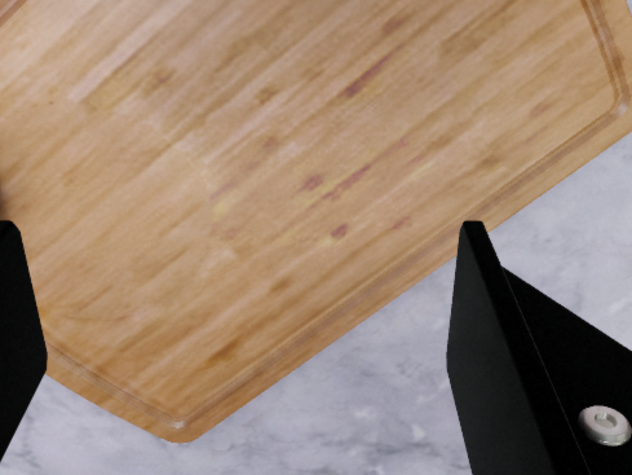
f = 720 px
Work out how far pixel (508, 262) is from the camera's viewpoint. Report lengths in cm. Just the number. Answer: 48.6
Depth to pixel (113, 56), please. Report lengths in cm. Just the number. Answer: 38.5
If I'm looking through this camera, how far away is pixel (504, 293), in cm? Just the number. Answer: 7.4
